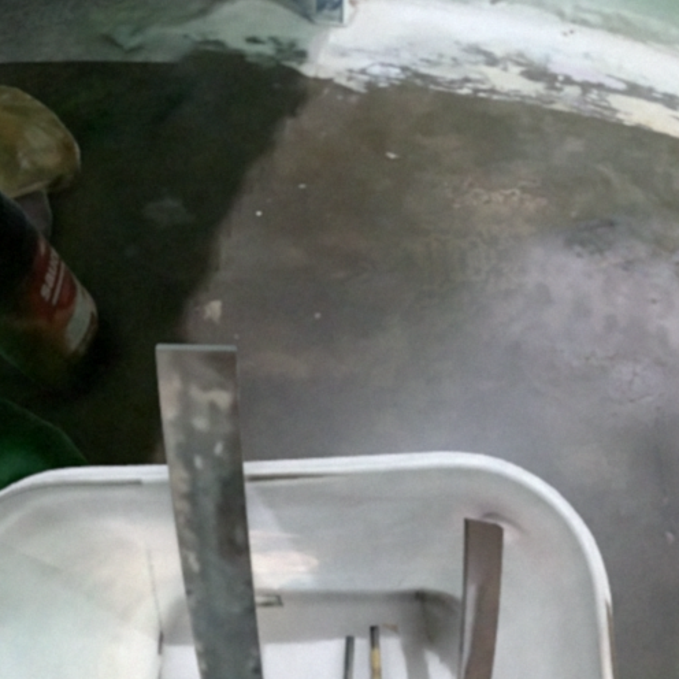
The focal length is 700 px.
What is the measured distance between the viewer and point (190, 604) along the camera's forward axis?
22.9 centimetres

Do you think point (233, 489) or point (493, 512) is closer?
point (233, 489)

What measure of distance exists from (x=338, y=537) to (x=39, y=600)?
0.443ft

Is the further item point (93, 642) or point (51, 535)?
point (93, 642)

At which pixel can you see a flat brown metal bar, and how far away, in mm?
(482, 560), 243 mm

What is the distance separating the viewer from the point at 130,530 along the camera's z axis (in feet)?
0.895

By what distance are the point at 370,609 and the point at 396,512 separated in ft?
0.593

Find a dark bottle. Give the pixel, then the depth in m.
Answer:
(14,286), 0.374 m

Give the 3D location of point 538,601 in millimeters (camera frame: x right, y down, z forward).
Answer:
(81, 107, 263)

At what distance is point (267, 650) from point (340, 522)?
0.609ft

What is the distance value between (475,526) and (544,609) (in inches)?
2.20

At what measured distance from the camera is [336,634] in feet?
1.322

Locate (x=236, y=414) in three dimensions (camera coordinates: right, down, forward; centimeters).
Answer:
(-3.0, 2.1, 19.8)

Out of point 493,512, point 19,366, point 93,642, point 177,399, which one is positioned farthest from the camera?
point 19,366

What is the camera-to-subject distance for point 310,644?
15.79 inches

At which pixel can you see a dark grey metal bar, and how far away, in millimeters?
(233, 671), 241 millimeters

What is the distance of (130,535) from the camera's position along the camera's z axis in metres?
0.282

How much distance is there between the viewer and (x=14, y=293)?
37.7 centimetres

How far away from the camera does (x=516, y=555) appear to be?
0.266m

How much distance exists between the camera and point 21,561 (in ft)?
0.813
